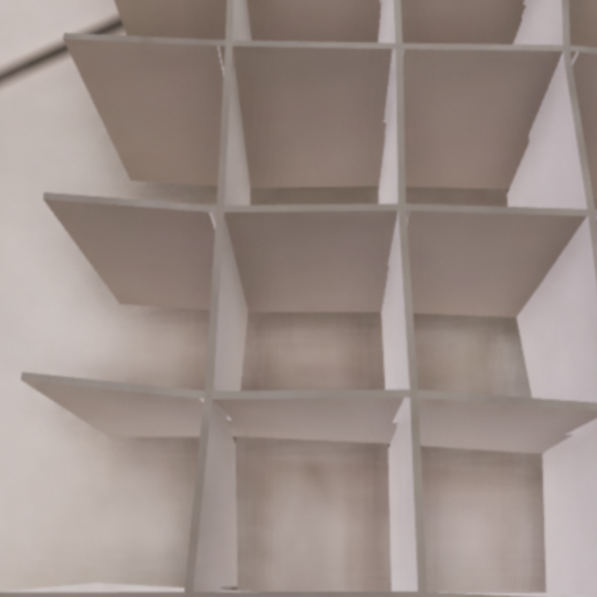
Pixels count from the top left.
measured depth of the grey cardboard divider grid seen at (357,45) (millimeters):
84
distance camera to pixel (135,141) (millimeters):
103
estimated 3D distance, the grey cardboard divider grid seen at (357,45) to pixel (460,137) (millimeters):
22
